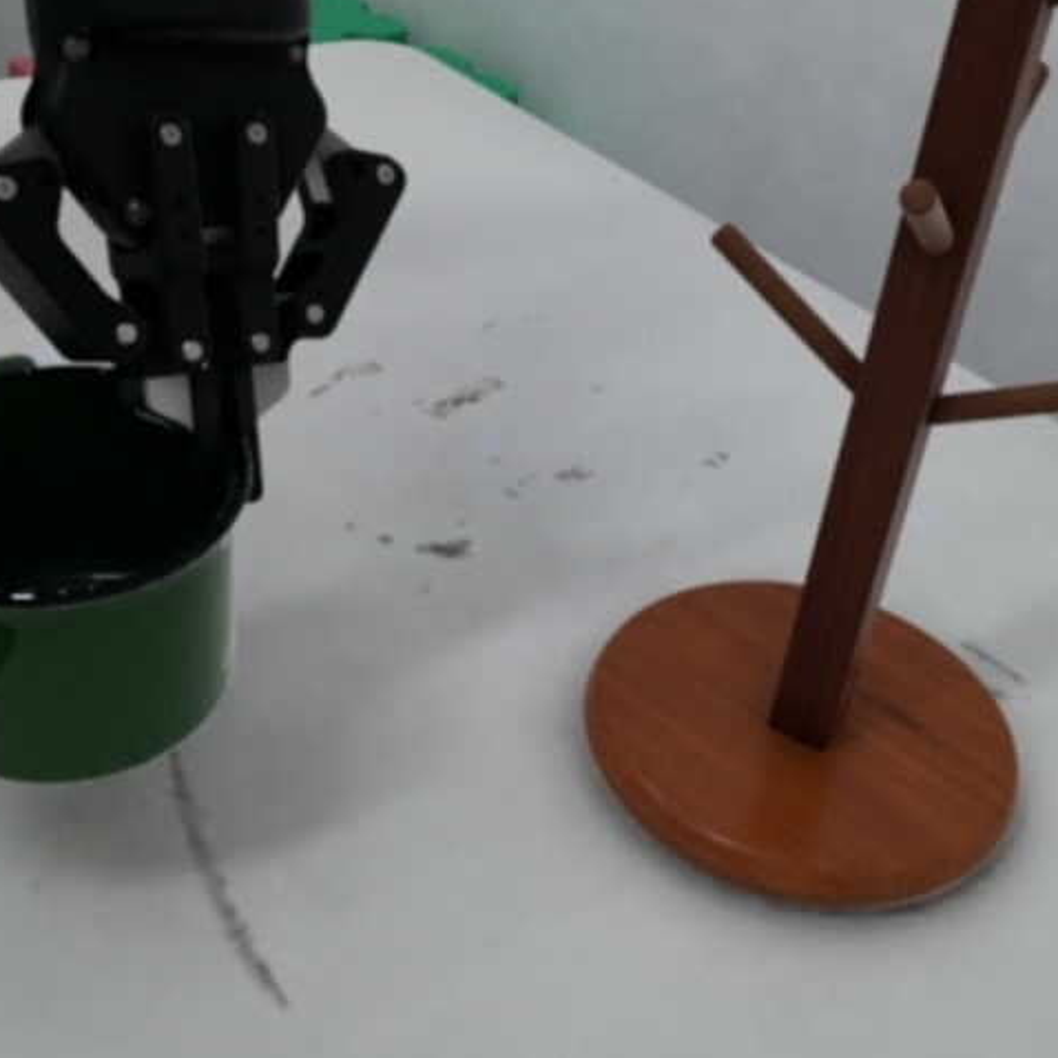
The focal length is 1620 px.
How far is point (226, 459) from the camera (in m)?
0.441
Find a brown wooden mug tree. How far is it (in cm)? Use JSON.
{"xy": [822, 791], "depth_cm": 51.2}
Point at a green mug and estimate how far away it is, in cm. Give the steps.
Pixel: (91, 660)
Edges: (23, 783), (63, 365)
Span in pixels = √((63 - 23)² + (783 - 365)²) = 420 px
True span ≈ 11.4 cm
Depth = focal length × true span / span in pixels = 1620 × 11.4 / 420 = 44.0 cm
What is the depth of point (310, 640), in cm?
56.6
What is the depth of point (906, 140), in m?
1.033
